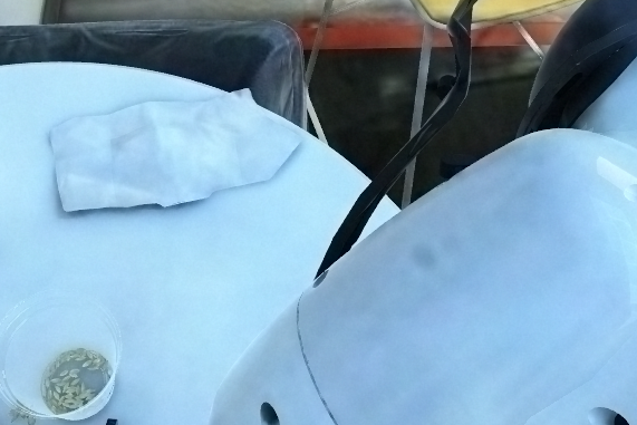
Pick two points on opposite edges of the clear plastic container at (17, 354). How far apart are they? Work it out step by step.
Real span ~ 9.5 cm
Edges: (52, 419), (57, 289)
Apparent span = sqrt((57 - 52)**2 + (419 - 289)**2) = 130 px
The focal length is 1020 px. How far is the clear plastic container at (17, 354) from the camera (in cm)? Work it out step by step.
Depth = focal length * real span / apparent span = 1020 * 9.5 / 130 = 74.5 cm
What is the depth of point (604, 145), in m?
0.296
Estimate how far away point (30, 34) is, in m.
1.314
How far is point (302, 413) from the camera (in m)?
0.310
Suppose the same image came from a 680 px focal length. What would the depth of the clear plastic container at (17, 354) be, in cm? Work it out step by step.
Depth = focal length * real span / apparent span = 680 * 9.5 / 130 = 49.7 cm
